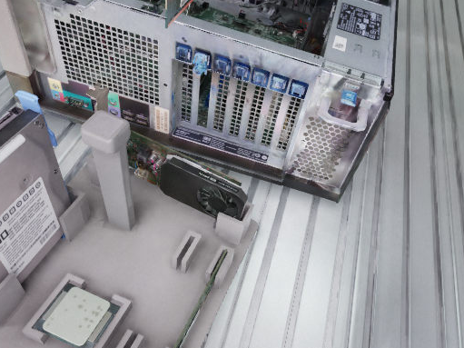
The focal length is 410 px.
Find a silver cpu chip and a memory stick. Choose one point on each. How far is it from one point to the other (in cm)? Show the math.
Silver cpu chip: at (74, 312), depth ≈ 35.8 cm
Memory stick: at (177, 4), depth ≈ 34.3 cm
Offset across the image ≈ 27.5 cm
Depth offset = 35.8 - 34.3 = 1.5 cm
Distance = sqrt(offset across the image^2 + depth offset^2) = sqrt(27.5^2 + 1.5^2) = 27.5 cm
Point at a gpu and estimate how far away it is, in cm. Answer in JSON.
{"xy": [205, 196], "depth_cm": 43.1}
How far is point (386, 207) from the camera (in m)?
0.539
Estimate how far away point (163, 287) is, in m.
0.404
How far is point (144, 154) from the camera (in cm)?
42.2
